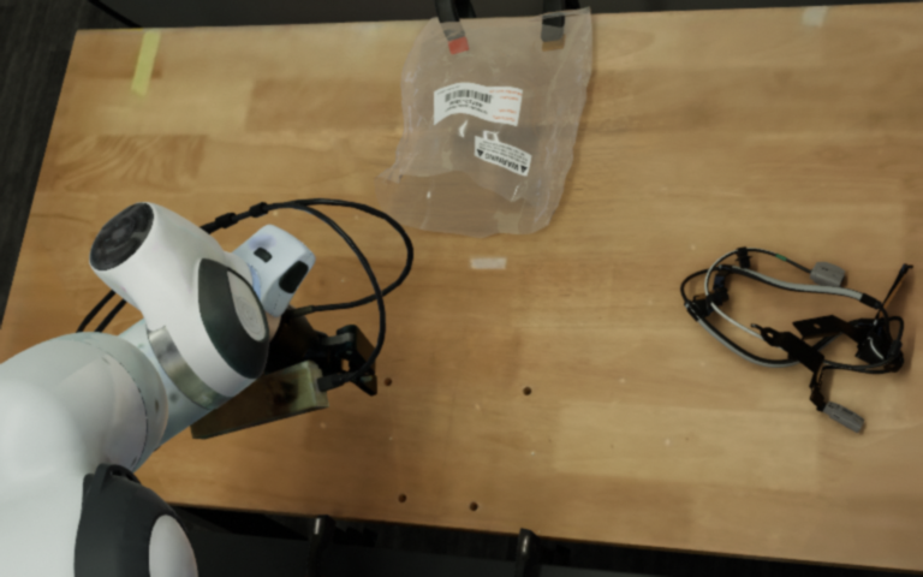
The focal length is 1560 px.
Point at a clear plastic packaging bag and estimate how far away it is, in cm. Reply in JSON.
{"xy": [508, 146], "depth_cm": 166.6}
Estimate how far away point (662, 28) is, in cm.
175.0
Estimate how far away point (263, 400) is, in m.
1.375
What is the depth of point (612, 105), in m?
1.736
